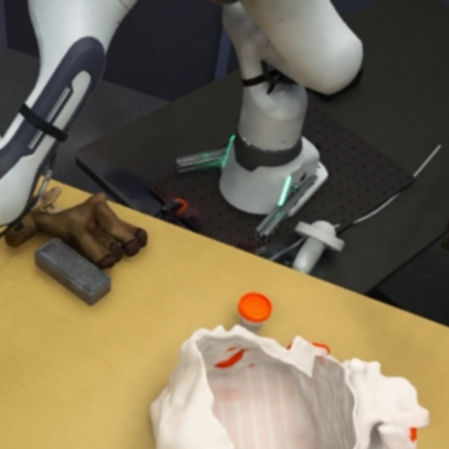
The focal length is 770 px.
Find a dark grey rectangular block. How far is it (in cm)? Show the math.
Position in the image: (90, 282)
Endpoints: (40, 247), (104, 295)
Size in pixels = √((104 − 40)² + (295 − 247)²) = 80 px
Physical size ≈ 13.0 cm
Distance from the camera = focal length × physical size ÷ size in pixels = 770 × 13.0 ÷ 80 = 125.1 cm
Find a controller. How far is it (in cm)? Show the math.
Position in the image: (324, 234)
Endpoints: (297, 225), (319, 257)
Size in pixels = √((319 − 297)² + (257 − 225)²) = 39 px
Physical size ≈ 6.8 cm
Distance from the camera = focal length × physical size ÷ size in pixels = 770 × 6.8 ÷ 39 = 134.3 cm
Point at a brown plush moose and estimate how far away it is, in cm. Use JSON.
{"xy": [87, 215], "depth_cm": 123.8}
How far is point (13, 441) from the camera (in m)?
1.03
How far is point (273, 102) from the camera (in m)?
1.27
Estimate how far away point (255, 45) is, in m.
1.22
